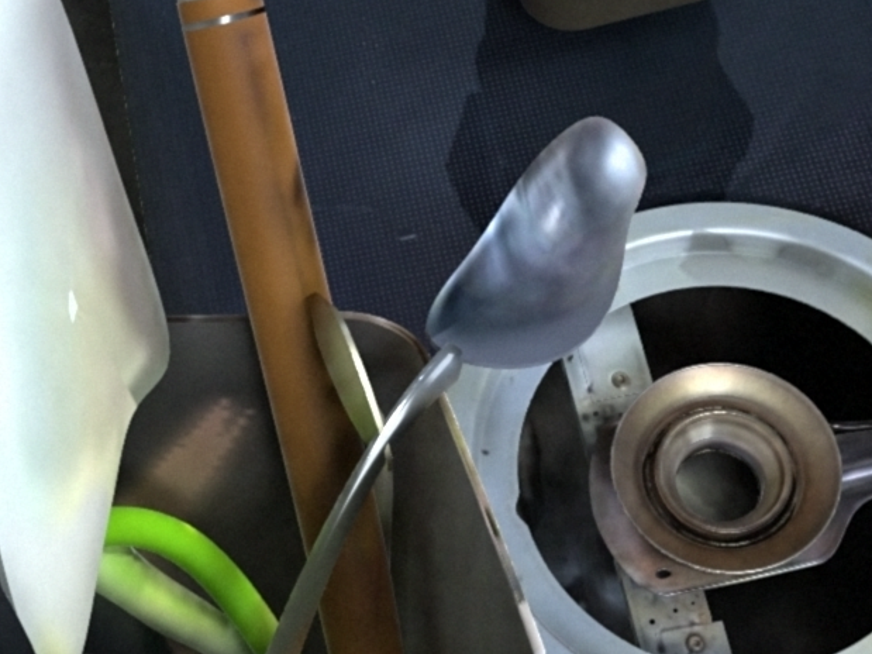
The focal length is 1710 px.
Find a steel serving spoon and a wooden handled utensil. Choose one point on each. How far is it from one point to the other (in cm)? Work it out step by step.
Steel serving spoon: at (548, 243), depth ≈ 33.7 cm
Wooden handled utensil: at (283, 303), depth ≈ 30.9 cm
Offset in the image plane ≈ 5.4 cm
Depth offset = 33.7 - 30.9 = 2.8 cm
Total distance = √(offset in the image plane² + depth offset²) = √(5.4² + 2.8²) = 6.1 cm
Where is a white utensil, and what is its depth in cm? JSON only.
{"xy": [59, 198], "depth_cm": 29.3}
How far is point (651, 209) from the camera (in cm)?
66.8
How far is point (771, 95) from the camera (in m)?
0.683
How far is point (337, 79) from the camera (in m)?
0.709
